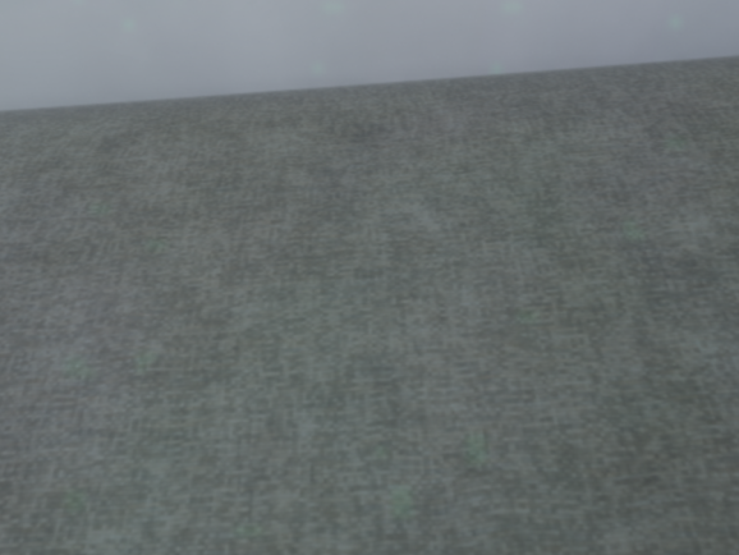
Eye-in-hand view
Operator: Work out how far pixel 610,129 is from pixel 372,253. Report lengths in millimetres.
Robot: 122 millimetres
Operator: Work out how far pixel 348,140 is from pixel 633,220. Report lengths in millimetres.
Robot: 124 millimetres
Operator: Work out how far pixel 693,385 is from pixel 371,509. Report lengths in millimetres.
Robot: 104 millimetres
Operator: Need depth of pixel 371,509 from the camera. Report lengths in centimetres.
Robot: 22.1 centimetres
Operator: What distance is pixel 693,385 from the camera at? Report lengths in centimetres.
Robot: 23.8 centimetres
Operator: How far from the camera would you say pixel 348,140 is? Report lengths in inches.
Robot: 13.2 inches
